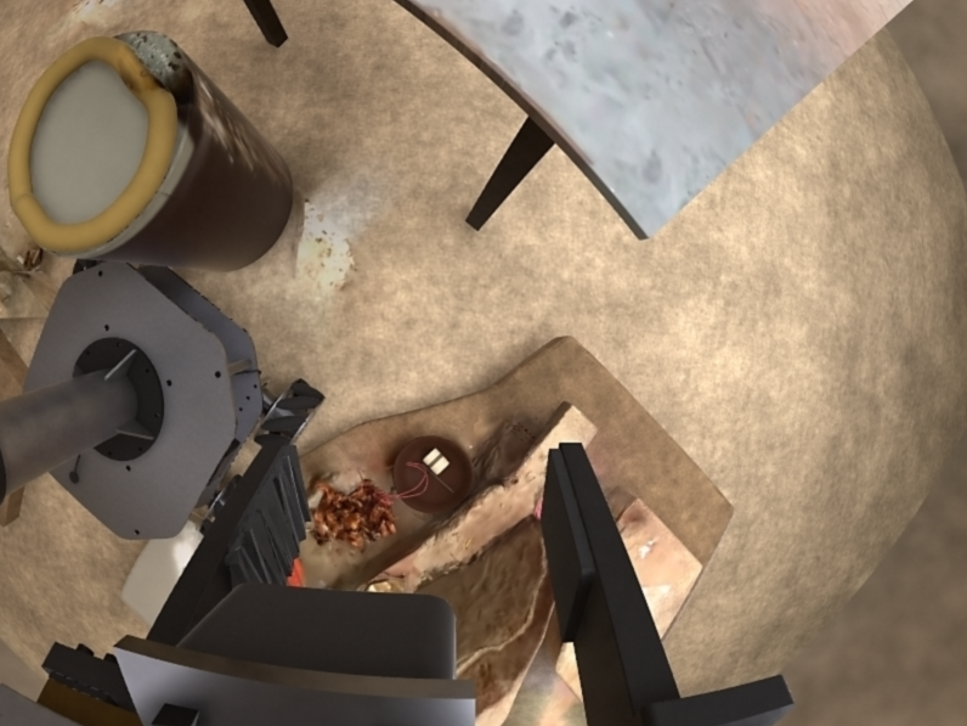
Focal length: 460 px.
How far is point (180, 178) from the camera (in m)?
0.467
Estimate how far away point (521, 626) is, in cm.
72.6
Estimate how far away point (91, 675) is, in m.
0.052
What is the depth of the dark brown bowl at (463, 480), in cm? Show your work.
True span ≈ 17.7 cm
Opposite edges: (392, 474), (473, 474)
Span in the image = 473 - 392 = 81 px
Depth = focal length · true span / span in the image = 460 · 17.7 / 81 = 100.5 cm
